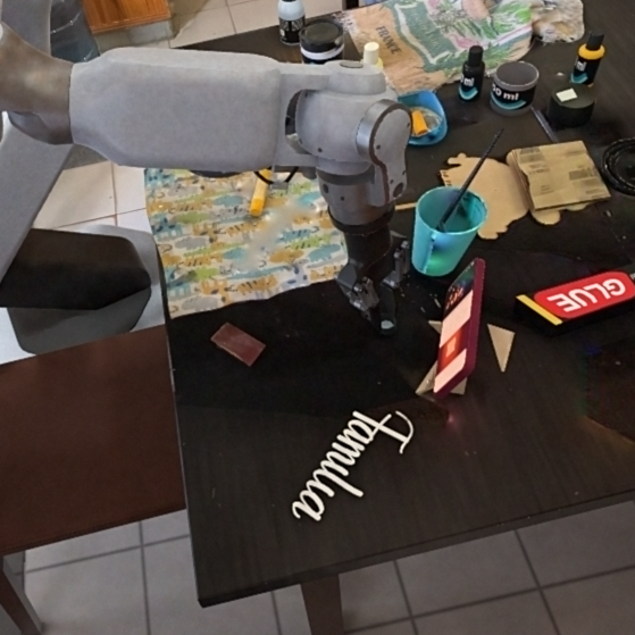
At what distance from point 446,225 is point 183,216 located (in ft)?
1.207

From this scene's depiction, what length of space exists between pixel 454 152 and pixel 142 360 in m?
0.659

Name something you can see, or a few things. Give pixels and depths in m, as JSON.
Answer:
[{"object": "wooden chair", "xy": [75, 414], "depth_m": 1.271}, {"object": "glue box", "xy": [573, 308], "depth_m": 0.879}, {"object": "turquoise cup", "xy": [441, 257], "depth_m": 0.909}, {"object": "dark tin", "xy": [577, 97], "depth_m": 1.087}]

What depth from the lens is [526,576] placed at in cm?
152.9

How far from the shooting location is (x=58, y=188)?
7.469 feet

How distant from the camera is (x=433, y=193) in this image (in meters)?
0.910

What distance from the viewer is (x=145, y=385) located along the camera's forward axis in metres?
1.299

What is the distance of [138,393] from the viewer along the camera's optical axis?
1290 millimetres

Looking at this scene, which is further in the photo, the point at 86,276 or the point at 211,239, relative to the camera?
the point at 86,276

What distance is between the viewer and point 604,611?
58.54 inches

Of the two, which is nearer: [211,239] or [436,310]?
[436,310]

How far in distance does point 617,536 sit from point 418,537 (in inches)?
38.57

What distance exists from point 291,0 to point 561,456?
2.763 ft

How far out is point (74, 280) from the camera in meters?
1.501

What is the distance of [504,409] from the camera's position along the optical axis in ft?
2.752

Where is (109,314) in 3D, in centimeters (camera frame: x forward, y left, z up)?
(159.3, 46.0, 0.8)

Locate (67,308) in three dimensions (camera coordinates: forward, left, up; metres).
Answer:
(1.550, 0.541, 0.020)

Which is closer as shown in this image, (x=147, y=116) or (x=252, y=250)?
(x=147, y=116)
